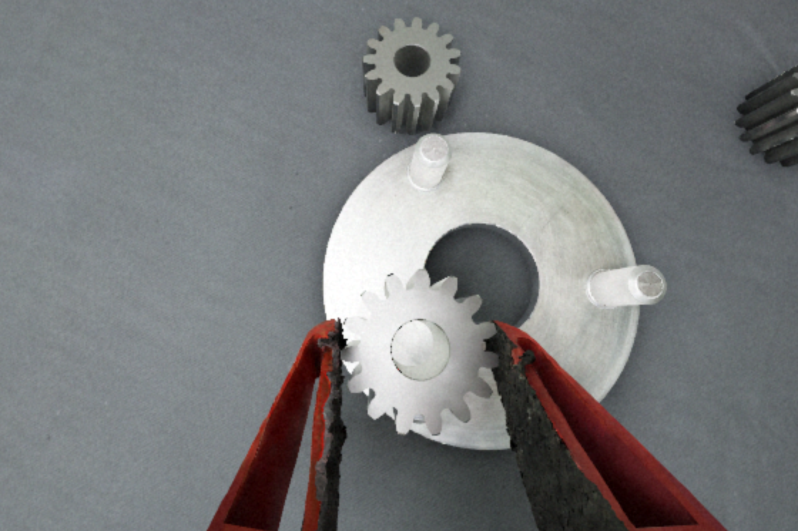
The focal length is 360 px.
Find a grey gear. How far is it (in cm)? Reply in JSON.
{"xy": [455, 346], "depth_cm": 9.3}
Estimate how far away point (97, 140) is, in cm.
17.2
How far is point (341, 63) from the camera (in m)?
0.180
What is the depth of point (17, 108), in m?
0.174
